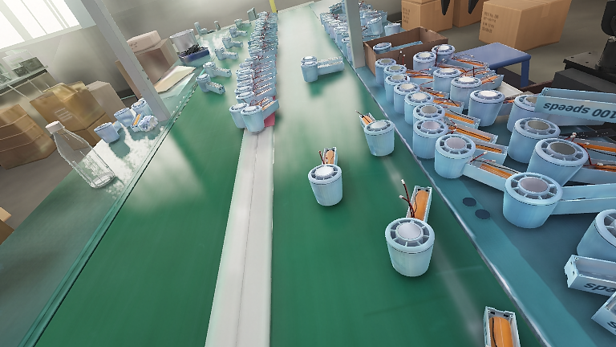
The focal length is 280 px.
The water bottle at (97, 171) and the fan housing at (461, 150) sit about 34 in from each other.
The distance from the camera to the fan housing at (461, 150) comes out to 18 in.
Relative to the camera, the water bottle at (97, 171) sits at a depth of 29 in.
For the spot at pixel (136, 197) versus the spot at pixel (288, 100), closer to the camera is the spot at pixel (136, 197).
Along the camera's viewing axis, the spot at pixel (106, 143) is 40 in out.
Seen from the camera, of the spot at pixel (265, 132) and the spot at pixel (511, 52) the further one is the spot at pixel (511, 52).
